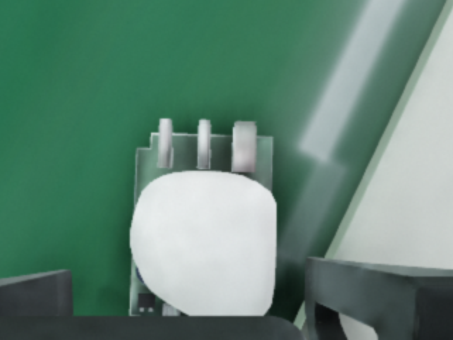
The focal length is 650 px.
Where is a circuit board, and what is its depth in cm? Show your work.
Position in the image: (220, 225)
Edge pixels: (132, 217), (276, 217)
Size in pixels = 276 − 132 = 144 px
True size ≈ 3.5 cm
Distance from the camera = focal length × true size ÷ size in pixels = 650 × 3.5 ÷ 144 = 15.8 cm
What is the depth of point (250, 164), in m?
0.162
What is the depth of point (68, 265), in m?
0.176
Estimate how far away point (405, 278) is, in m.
0.094
